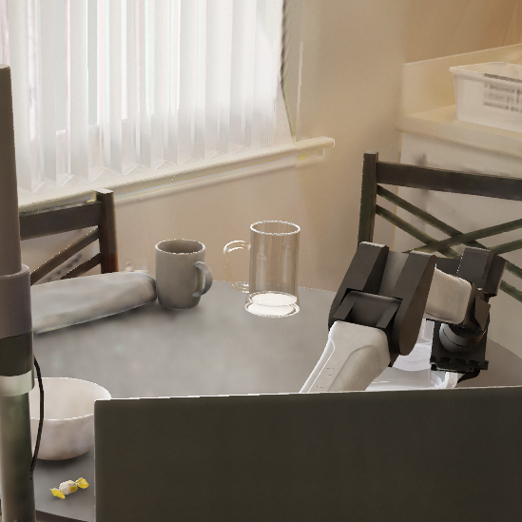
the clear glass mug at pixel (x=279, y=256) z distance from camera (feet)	9
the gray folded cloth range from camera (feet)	9
